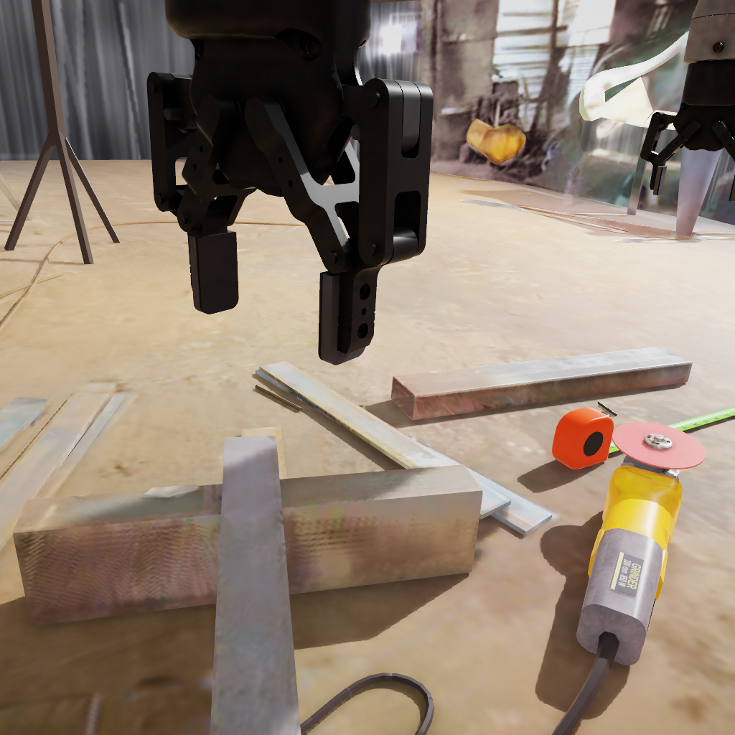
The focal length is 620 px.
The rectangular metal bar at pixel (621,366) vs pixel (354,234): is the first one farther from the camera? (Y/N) Y
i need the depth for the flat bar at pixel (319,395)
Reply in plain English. The flat bar at pixel (319,395) lies at roughly 90.1 cm from the camera.
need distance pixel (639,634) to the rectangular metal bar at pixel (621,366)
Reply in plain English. The estimated distance from the rectangular metal bar at pixel (621,366) to pixel (639,634) is 60.3 cm.
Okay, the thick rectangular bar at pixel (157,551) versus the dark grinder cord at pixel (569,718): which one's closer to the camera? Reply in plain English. Of the thick rectangular bar at pixel (157,551) and the dark grinder cord at pixel (569,718), the one in front from the camera's view is the dark grinder cord.
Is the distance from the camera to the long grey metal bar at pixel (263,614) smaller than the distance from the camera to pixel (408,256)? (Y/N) N
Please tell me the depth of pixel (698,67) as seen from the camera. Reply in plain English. The camera sees pixel (698,67) at a depth of 74.6 cm.
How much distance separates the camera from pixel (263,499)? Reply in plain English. Pixel (263,499) sits 50.5 cm from the camera.
